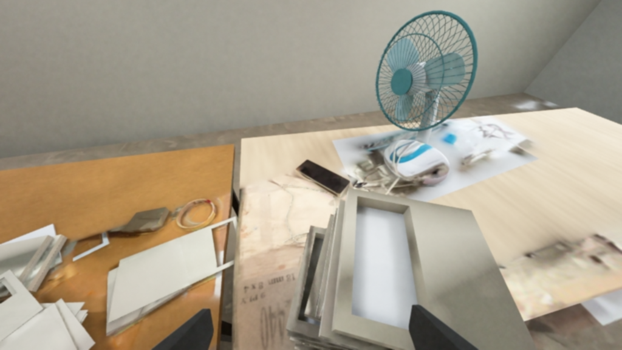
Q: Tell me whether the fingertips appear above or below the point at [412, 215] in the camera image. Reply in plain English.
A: In the camera image, the fingertips are below the point at [412, 215].
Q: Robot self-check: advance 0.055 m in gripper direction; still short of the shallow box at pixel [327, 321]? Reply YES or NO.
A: NO
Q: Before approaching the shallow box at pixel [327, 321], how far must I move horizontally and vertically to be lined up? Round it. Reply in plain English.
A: Just 0.01 m to the right and 0.06 m down.
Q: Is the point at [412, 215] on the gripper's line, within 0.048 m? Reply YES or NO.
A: NO
